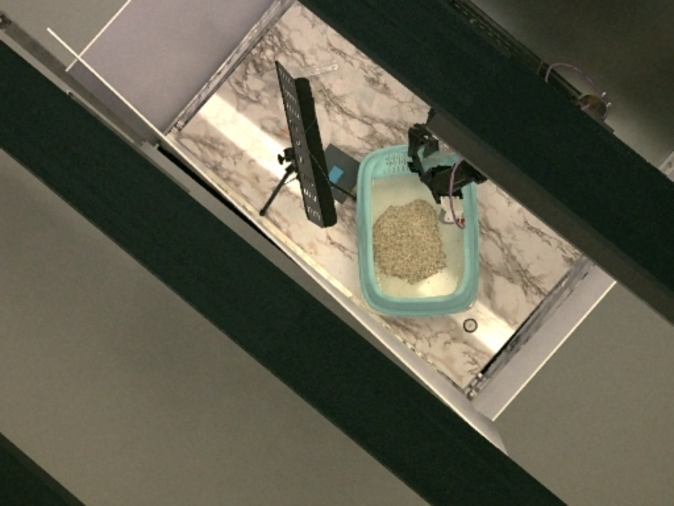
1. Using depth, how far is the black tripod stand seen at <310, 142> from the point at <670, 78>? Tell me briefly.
Around 1.12 m, point to point.
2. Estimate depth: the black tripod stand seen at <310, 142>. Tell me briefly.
3.88 m from the camera.
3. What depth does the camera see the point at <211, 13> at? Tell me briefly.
Depth: 3.99 m.
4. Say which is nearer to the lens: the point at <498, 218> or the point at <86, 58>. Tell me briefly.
The closer one is the point at <86, 58>.
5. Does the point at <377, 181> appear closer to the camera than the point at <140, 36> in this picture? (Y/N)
N
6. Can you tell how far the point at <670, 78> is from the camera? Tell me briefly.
Roughly 4.28 m from the viewpoint.
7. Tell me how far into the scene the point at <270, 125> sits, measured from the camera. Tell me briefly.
Somewhere near 4.33 m.
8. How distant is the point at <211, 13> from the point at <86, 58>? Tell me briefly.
It comes to 0.60 m.
